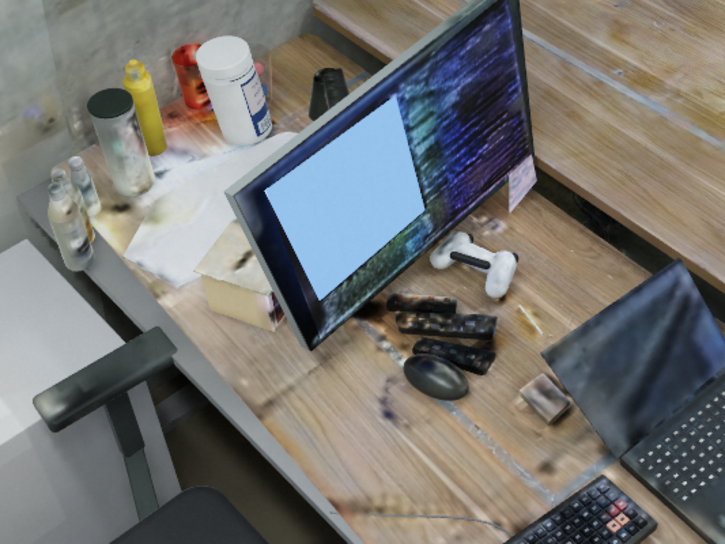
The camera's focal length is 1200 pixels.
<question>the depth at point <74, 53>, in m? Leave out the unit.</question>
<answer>2.34</answer>
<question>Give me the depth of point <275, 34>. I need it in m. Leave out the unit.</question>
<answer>2.65</answer>
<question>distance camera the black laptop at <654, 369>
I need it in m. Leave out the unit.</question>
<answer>1.92</answer>
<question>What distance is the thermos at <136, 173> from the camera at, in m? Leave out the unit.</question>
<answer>2.33</answer>
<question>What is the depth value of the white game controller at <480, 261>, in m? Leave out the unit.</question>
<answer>2.13</answer>
